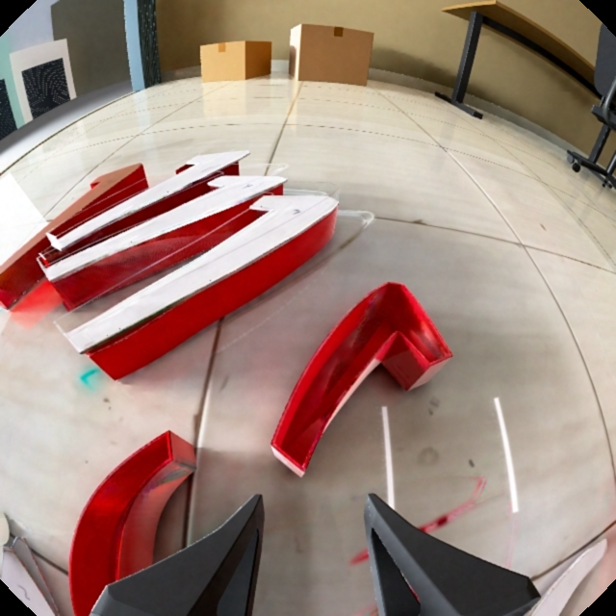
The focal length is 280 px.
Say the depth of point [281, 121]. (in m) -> Roughly 0.582 meters.
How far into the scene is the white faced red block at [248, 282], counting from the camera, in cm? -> Roughly 21.8 centimeters.
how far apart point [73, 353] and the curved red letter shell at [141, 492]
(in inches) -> Roughly 6.2 inches.
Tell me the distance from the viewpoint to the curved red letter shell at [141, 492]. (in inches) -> Roughly 4.1 inches.
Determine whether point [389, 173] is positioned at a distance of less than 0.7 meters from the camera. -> Yes.
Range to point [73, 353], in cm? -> Roughly 18.7 centimeters.
